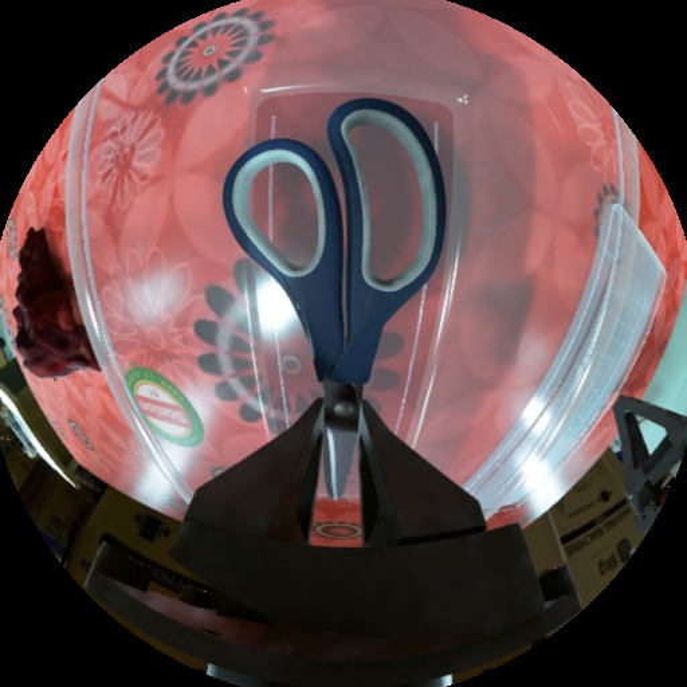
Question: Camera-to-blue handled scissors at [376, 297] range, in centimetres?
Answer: 8.0 centimetres

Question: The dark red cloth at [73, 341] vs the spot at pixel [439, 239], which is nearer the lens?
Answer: the spot at pixel [439, 239]

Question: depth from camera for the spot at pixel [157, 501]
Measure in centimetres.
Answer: 24.5 centimetres

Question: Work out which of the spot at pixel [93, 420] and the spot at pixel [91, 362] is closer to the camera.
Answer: the spot at pixel [91, 362]

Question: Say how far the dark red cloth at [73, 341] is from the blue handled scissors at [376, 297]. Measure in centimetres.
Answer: 19.7 centimetres

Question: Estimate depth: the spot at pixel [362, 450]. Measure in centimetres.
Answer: 9.7 centimetres

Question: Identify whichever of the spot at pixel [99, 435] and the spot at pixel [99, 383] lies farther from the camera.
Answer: the spot at pixel [99, 435]

